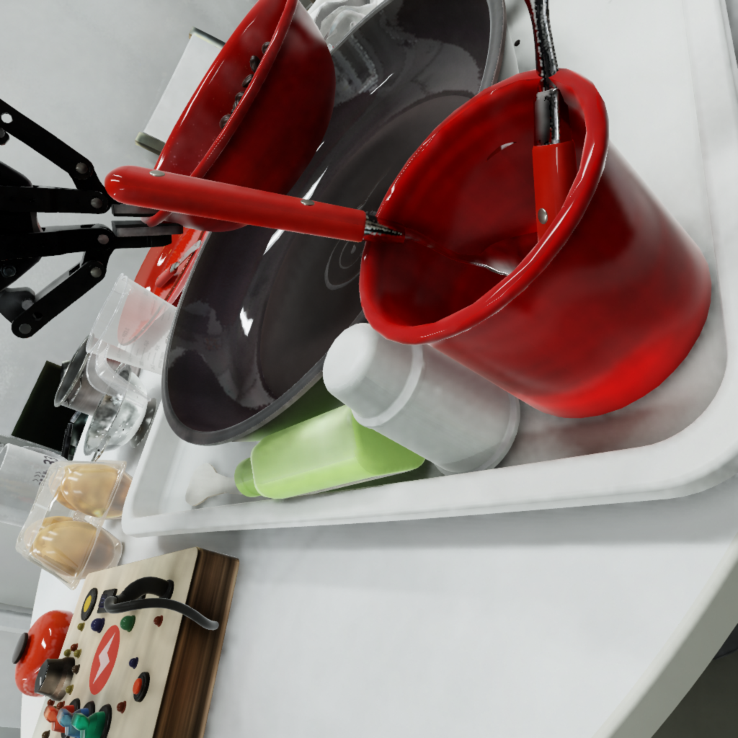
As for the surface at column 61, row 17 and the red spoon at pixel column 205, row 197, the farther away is the surface at column 61, row 17.
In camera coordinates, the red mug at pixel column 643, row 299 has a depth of 16.4 centimetres.
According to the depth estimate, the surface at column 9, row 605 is 131.2 centimetres from the camera.
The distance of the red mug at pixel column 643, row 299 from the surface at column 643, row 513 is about 6.6 centimetres.
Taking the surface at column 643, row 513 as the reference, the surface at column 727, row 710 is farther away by 55.6 centimetres.
